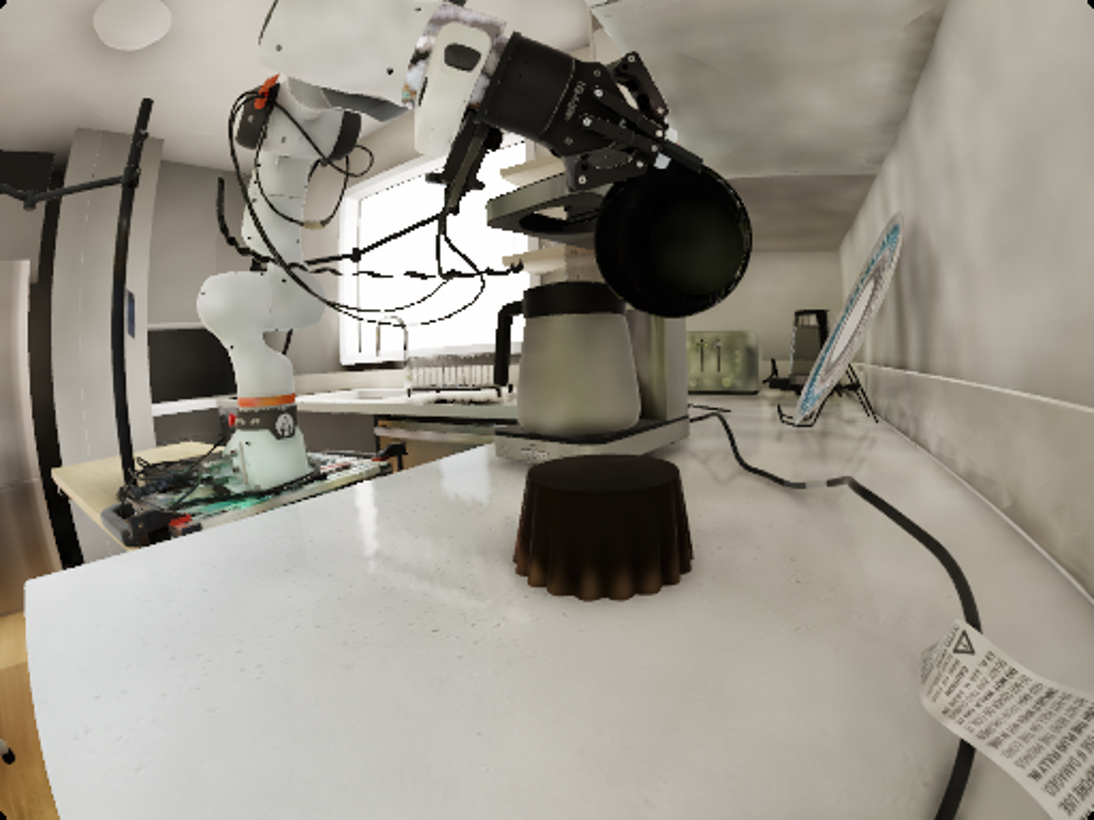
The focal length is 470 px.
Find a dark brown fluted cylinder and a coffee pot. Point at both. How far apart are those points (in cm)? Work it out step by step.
Dark brown fluted cylinder: pixel (644, 519), depth ≈ 24.1 cm
Coffee pot: pixel (569, 368), depth ≈ 51.6 cm
Offset across the image ≈ 10.8 cm
Depth offset = 51.6 - 24.1 = 27.5 cm
Straight-line distance = √(offset across the image² + depth offset²) = √(10.8² + 27.5²) = 29.5 cm
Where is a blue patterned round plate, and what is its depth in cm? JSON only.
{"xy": [864, 274], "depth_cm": 78.9}
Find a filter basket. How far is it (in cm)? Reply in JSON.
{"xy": [706, 238], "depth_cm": 43.8}
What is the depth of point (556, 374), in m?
0.520
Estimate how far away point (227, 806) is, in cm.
8.4
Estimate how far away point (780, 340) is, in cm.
151.4
